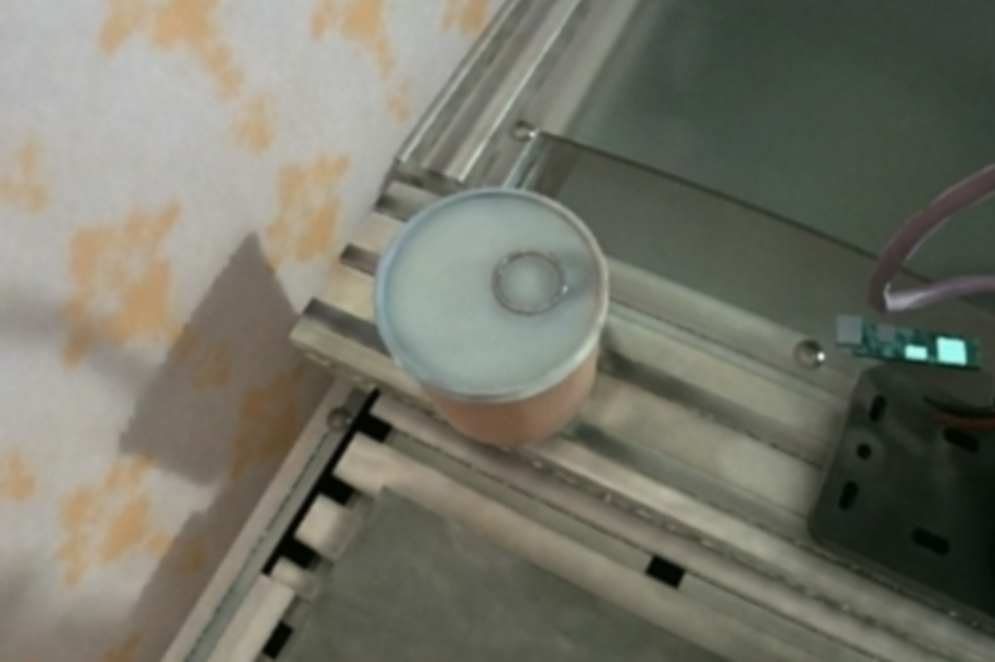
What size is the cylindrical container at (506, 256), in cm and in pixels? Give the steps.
Physical size: about 8.6 cm
Opposite edges: (420, 211), (583, 403)
Size in the image = sqrt((583 - 420)^2 + (403 - 211)^2) = 252 px
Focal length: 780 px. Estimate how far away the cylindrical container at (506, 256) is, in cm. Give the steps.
Distance = focal length * physical size / size in the image = 780 * 8.6 / 252 = 26.6 cm
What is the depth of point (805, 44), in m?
0.324
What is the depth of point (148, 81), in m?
0.213
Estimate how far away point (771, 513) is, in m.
0.253
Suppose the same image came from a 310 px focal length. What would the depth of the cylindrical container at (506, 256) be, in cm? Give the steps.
Distance = focal length * physical size / size in the image = 310 * 8.6 / 252 = 10.6 cm
